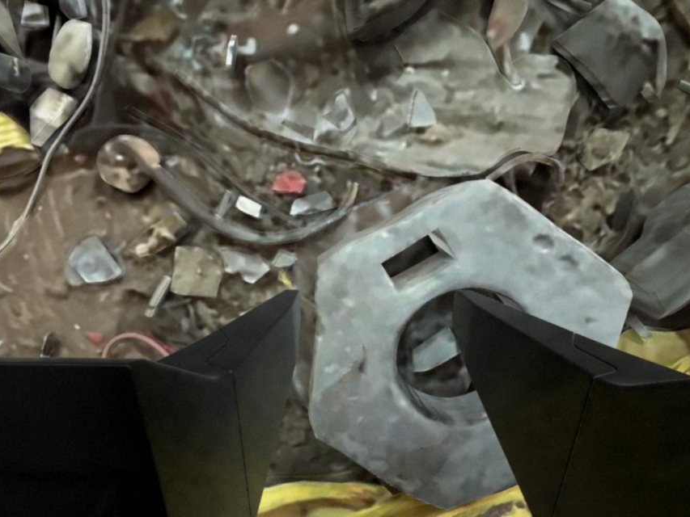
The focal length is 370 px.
Of the point at <482, 347> and the point at <133, 252>, nearest the camera position is the point at <482, 347>.
The image puts the cream chunk located at <76, 53> at a depth of 188 mm.
In camera coordinates, the dark grey curved plate located at <630, 69> has a depth of 208 mm.
